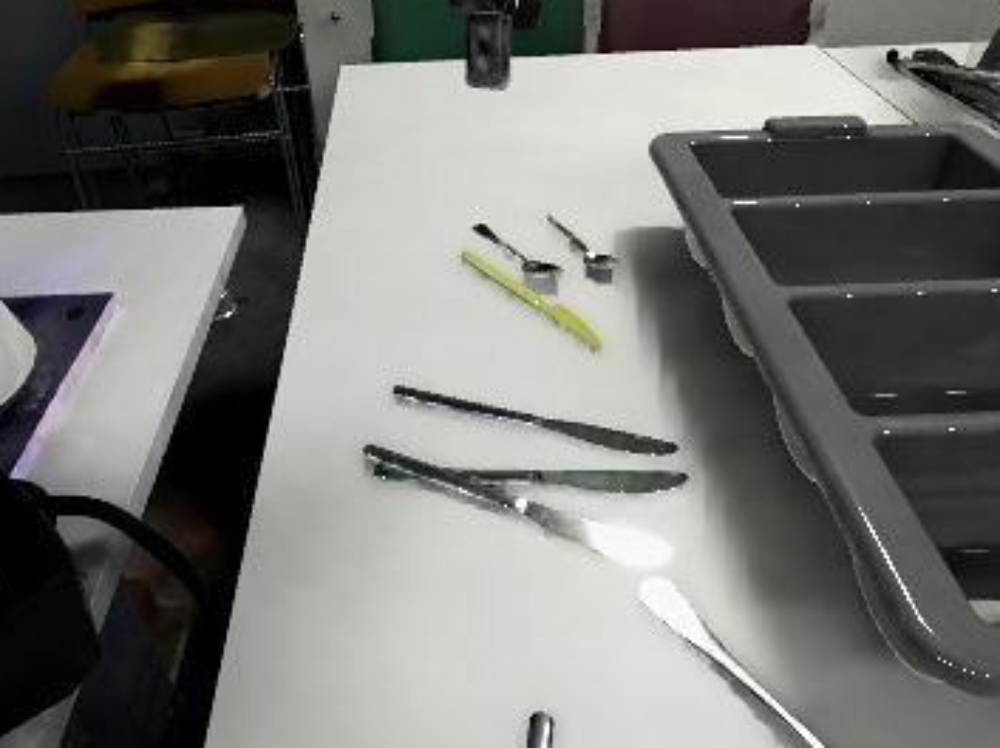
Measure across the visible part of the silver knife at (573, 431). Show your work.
Actual size ≈ 21.2 cm
Edge pixels: (394, 394), (676, 452)
Size in the image = √((676 − 394)² + (452 − 394)²) = 288 px
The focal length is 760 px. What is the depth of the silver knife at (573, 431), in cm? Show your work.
Distance = focal length × actual size ÷ size in the image = 760 × 21.2 ÷ 288 = 55.9 cm
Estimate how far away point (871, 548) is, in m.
0.362
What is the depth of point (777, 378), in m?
0.459
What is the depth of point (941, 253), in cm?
65.0
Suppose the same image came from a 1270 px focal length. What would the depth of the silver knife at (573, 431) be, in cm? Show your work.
Distance = focal length × actual size ÷ size in the image = 1270 × 21.2 ÷ 288 = 93.5 cm
